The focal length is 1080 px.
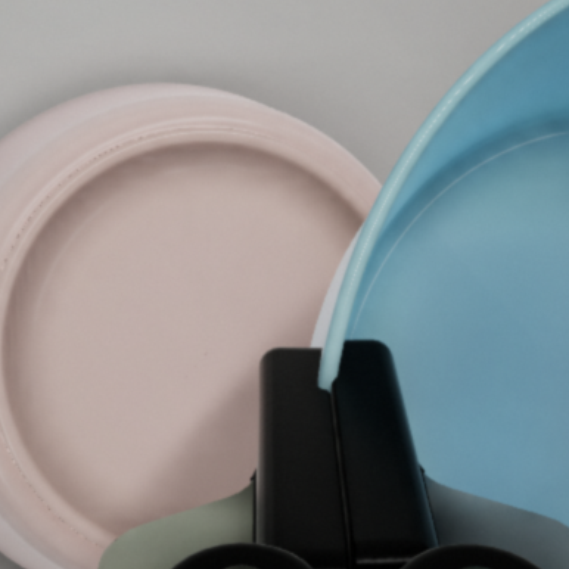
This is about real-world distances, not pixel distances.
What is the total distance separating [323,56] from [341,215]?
0.065 metres

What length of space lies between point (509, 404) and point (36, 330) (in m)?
0.088

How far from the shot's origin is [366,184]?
0.711ft

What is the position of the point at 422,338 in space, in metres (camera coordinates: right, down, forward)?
(0.020, 0.008, 0.155)

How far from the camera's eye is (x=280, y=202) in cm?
21.1

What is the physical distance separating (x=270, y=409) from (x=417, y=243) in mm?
59

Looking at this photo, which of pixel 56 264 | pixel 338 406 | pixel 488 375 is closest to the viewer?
pixel 338 406

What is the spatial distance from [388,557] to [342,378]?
0.027m

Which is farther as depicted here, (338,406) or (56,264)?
(56,264)

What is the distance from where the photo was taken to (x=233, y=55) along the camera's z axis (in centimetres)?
25.8

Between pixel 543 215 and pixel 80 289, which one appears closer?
pixel 543 215

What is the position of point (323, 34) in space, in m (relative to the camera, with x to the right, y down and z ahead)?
(0.010, -0.062, 0.264)

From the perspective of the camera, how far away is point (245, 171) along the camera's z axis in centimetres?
21.0

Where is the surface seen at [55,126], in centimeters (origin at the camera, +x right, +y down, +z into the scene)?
(-4.7, -3.3, 22.0)

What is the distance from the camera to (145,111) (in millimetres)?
206

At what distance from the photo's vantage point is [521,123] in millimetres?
155

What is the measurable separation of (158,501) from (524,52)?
0.119m

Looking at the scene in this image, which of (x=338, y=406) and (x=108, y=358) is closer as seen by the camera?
(x=338, y=406)

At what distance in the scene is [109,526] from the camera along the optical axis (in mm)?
202

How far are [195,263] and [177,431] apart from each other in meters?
0.032

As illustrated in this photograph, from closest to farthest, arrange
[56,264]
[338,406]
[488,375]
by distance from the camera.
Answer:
[338,406], [488,375], [56,264]

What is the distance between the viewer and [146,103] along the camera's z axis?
209mm

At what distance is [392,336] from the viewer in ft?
0.503
